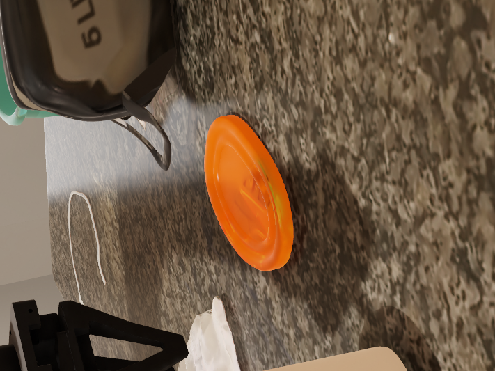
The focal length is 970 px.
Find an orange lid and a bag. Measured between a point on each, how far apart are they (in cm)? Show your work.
Orange lid: pixel (241, 196), depth ≈ 72.9 cm
Bag: pixel (89, 82), depth ≈ 77.5 cm
Offset across the image ≈ 15.2 cm
Depth offset = 77.5 − 72.9 = 4.6 cm
Straight-line distance = √(offset across the image² + depth offset²) = √(15.2² + 4.6²) = 15.9 cm
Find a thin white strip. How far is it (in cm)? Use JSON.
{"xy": [74, 192], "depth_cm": 119.4}
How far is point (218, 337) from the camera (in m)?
0.820
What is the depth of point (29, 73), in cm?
75.6
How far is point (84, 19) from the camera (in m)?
0.761
